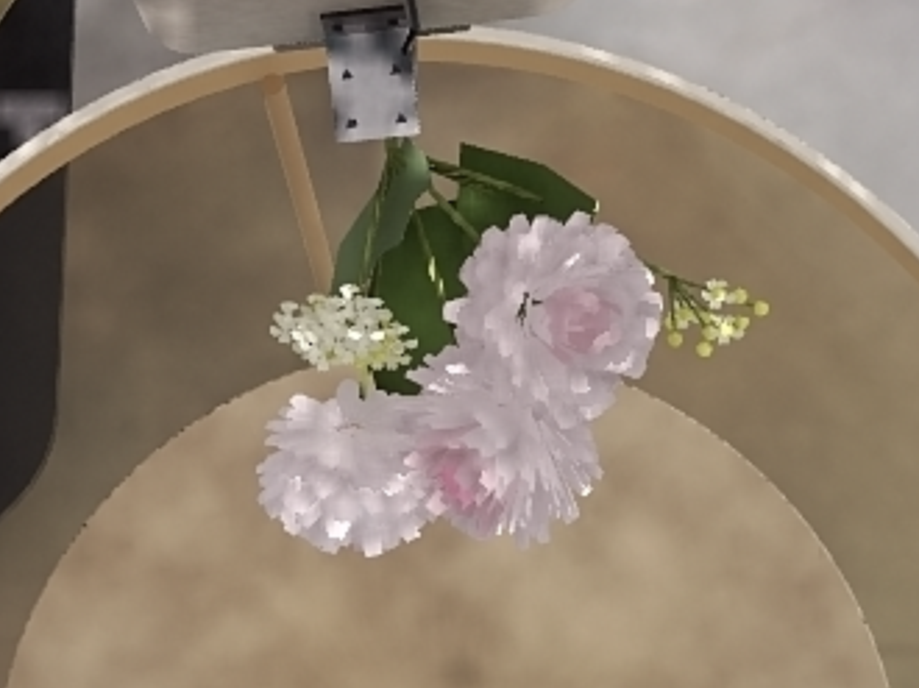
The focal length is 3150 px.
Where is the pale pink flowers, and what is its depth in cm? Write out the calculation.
Location: (466, 310)
Opposite edges: (368, 556), (592, 198)
Size in pixels = sqrt((592 - 368)^2 + (556 - 198)^2) = 422 px
True size ≈ 14.2 cm
Distance from the camera = focal length * true size / size in pixels = 3150 * 14.2 / 422 = 106.0 cm
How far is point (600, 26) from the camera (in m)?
1.886
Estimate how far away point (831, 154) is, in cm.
184.4
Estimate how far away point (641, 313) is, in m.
1.030
